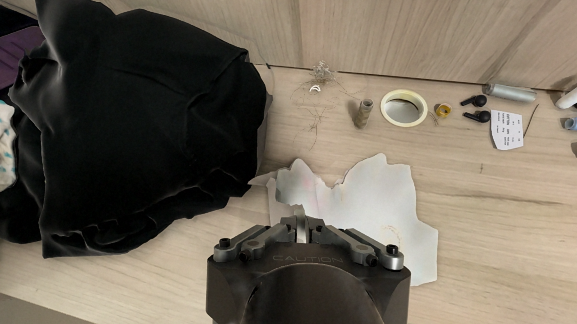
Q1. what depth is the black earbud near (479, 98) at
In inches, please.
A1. approximately 15.0 inches

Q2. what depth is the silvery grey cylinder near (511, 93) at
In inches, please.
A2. approximately 14.8 inches

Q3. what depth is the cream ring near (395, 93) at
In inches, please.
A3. approximately 16.4 inches

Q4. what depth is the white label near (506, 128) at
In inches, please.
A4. approximately 14.6 inches

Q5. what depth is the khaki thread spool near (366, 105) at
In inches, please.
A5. approximately 14.2 inches

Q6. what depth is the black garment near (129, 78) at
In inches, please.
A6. approximately 12.1 inches

